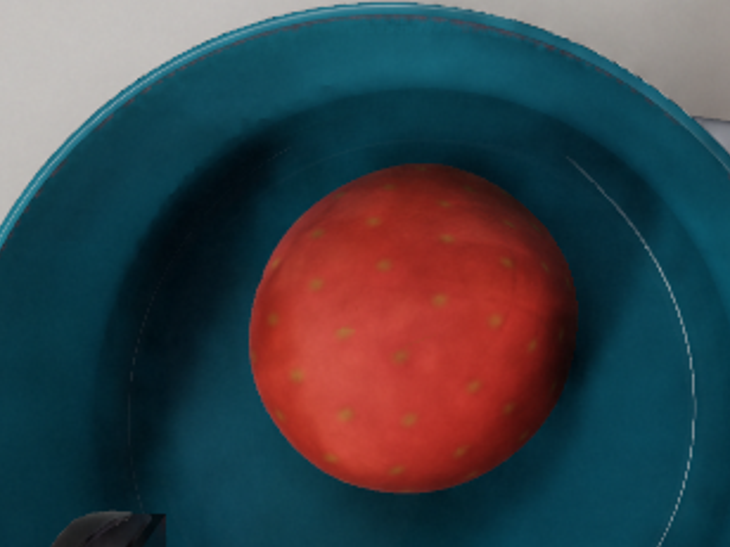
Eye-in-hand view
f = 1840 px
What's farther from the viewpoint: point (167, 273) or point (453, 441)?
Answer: Point (167, 273), I'd say.
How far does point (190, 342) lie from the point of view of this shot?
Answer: I'd estimate 308 millimeters.
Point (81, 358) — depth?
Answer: Approximately 290 millimeters.
